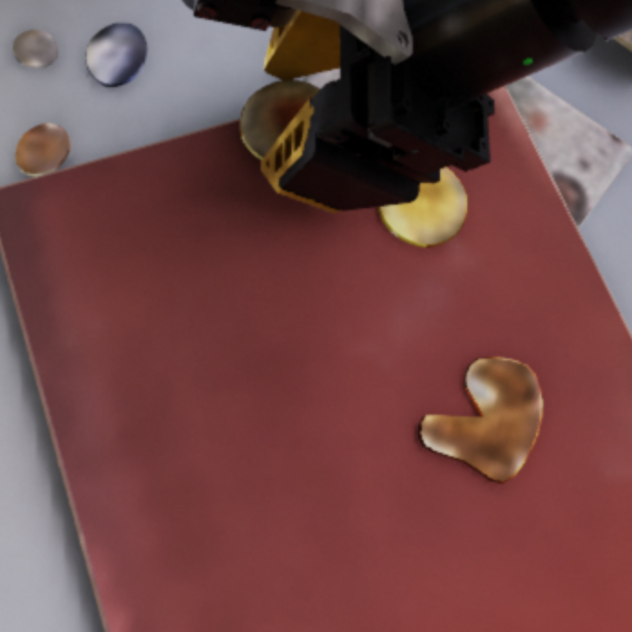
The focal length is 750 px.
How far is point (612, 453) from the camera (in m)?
0.326
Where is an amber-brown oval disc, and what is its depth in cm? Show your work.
Location: (35, 160)
Opposite edges: (21, 170), (63, 128)
Apparent size = √((63 − 21)² + (170 − 128)²) = 59 px
Physical size ≈ 2.9 cm
Depth = focal length × physical size ÷ apparent size = 750 × 2.9 ÷ 59 = 36.9 cm
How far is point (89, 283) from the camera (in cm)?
33.2
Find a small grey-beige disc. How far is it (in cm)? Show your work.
Location: (35, 42)
Opposite edges: (13, 48), (57, 48)
Apparent size = 57 − 13 = 44 px
Physical size ≈ 2.2 cm
Depth = focal length × physical size ÷ apparent size = 750 × 2.2 ÷ 44 = 37.5 cm
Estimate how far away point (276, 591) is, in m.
0.297
